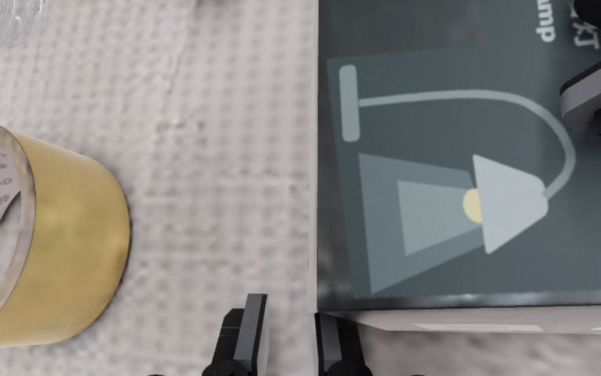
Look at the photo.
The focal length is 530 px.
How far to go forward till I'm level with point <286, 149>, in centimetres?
around 6.4cm
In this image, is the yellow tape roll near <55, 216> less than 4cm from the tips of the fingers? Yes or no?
no
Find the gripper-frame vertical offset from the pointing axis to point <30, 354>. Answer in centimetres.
5.2cm down
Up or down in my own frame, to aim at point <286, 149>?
up
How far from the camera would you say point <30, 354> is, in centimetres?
around 24.7cm
